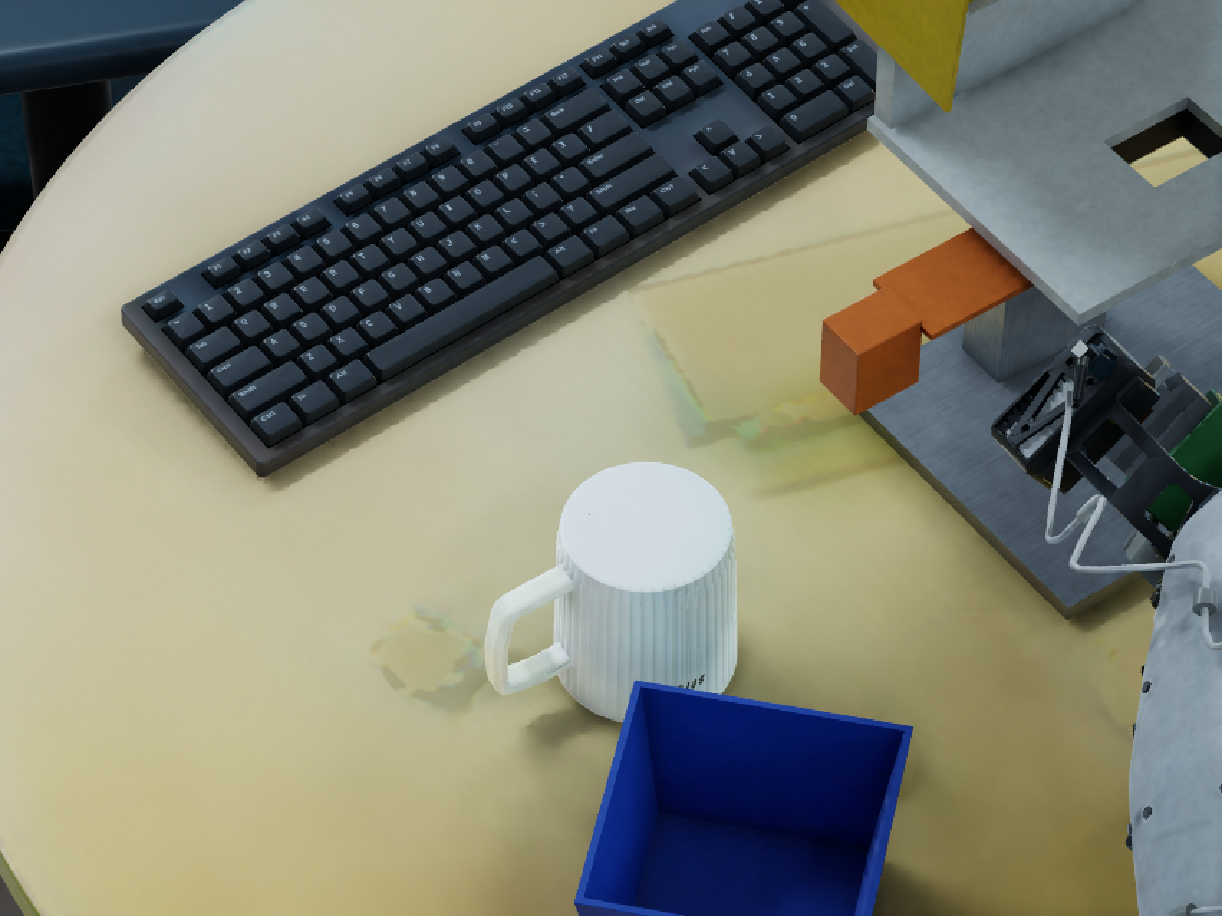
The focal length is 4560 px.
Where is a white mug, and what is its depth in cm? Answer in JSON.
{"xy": [658, 536], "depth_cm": 214.3}
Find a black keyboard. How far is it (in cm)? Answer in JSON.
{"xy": [315, 303], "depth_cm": 234.9}
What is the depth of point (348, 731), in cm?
219.3
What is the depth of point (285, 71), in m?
2.50
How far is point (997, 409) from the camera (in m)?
2.31
